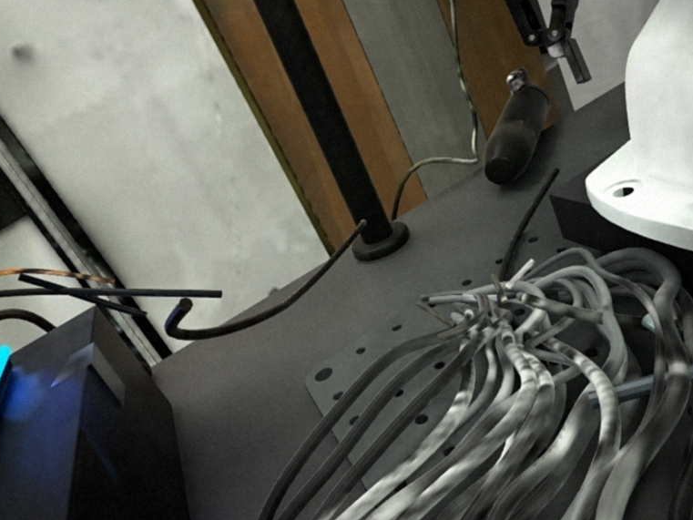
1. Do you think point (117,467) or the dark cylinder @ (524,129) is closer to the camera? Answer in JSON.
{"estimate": "point (117,467)"}
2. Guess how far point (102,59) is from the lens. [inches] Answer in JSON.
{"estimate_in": 46.9}
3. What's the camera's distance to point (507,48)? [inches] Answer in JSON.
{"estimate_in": 74.3}
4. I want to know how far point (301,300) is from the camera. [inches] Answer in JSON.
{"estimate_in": 18.0}
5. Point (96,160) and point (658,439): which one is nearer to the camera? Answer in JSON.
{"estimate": "point (658,439)"}
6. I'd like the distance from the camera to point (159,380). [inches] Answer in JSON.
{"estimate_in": 17.5}
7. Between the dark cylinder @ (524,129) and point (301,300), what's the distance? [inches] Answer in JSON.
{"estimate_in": 9.2}
